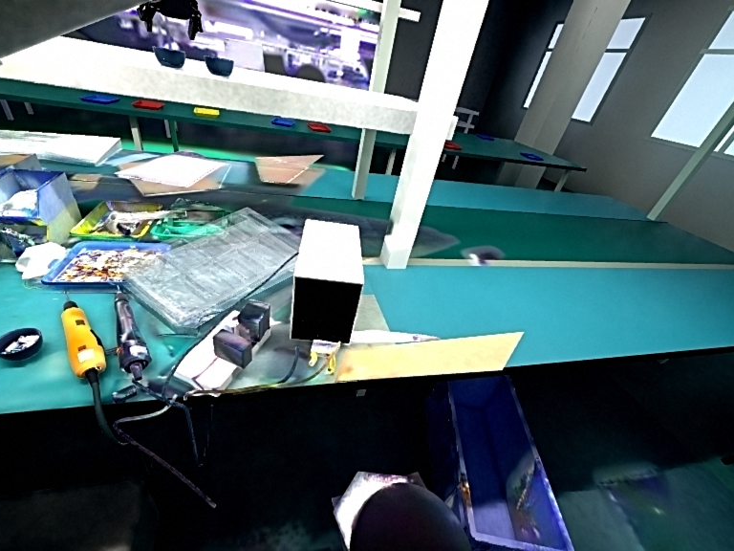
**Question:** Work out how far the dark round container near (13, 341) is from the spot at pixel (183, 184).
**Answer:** 85.7 centimetres

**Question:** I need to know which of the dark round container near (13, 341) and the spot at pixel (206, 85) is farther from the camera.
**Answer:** the spot at pixel (206, 85)

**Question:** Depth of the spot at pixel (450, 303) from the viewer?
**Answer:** 89.7 centimetres

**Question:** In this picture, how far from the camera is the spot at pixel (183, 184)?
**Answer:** 121.8 centimetres

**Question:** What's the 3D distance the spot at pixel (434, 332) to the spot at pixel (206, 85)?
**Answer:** 76.2 centimetres

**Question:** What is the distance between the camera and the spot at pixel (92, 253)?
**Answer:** 75.9 centimetres

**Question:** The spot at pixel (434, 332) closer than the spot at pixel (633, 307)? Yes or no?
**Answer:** yes

